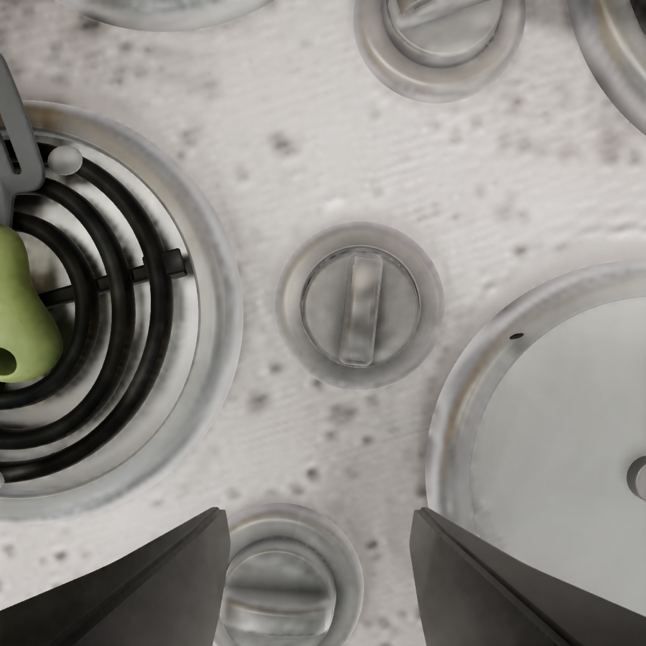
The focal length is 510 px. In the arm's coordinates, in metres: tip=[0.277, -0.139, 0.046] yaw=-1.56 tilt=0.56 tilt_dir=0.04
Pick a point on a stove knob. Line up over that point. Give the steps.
Stove knob: pixel (347, 294)
Going straight down, the gripper lands at: (325, 441)
Offset right in the image ~ 0.007 m
Offset up in the image ~ 0.047 m
Image right, in the arm's axes = (cos(yaw), sin(yaw)) = (cos(-1.56), sin(-1.56)) = (0.011, -1.000)
Image up, in the arm's axes = (-sin(yaw), cos(yaw)) = (1.000, 0.011)
Move = offset right * image right + offset up * image up = 0.007 * (0.011, -1.000) + 0.047 * (1.000, 0.011) = (0.047, -0.006) m
New position = tip + move = (0.277, -0.139) + (0.047, -0.006) = (0.324, -0.145) m
Length of the move = sqrt(0.047**2 + (-0.006)**2) = 0.047 m
Already lined up (within 0.02 m)? 0.047 >= 0.02, so no
